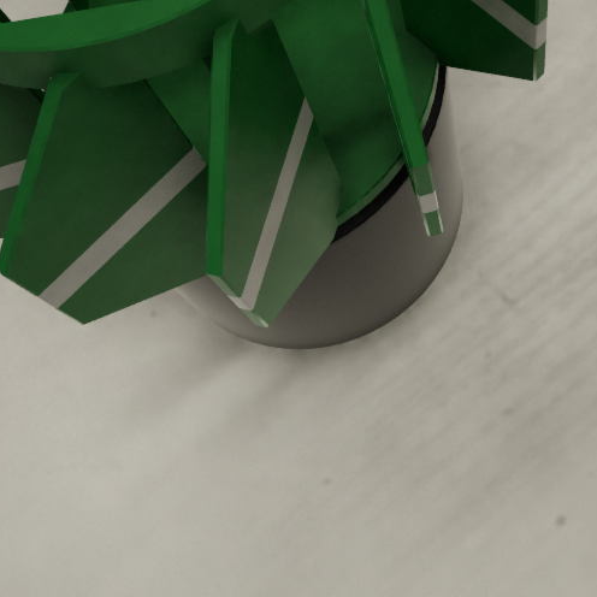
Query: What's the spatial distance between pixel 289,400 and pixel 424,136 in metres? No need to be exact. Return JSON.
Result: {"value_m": 0.08}
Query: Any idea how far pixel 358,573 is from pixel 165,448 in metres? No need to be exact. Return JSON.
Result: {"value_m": 0.05}
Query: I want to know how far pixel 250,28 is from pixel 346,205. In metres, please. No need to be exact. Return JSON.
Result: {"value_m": 0.06}
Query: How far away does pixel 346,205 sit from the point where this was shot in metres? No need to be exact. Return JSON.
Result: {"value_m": 0.16}
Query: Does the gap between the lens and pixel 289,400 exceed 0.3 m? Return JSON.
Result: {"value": false}
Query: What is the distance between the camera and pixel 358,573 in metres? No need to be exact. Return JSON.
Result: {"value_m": 0.21}
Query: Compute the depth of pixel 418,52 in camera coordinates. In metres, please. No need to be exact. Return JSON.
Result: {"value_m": 0.17}
